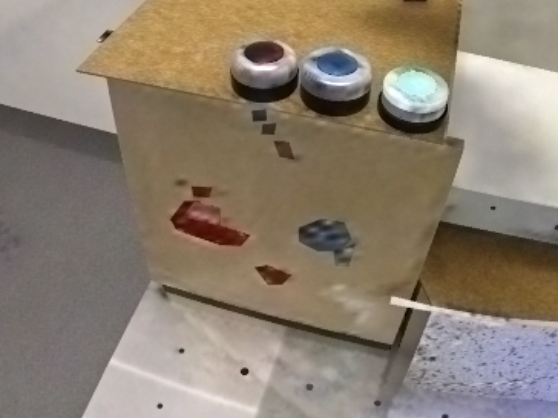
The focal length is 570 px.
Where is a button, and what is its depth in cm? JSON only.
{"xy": [393, 109], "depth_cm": 53.6}
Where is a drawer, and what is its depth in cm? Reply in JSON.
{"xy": [521, 141], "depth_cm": 70.2}
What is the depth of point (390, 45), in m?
0.657
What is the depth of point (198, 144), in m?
0.619
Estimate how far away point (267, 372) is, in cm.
77.2
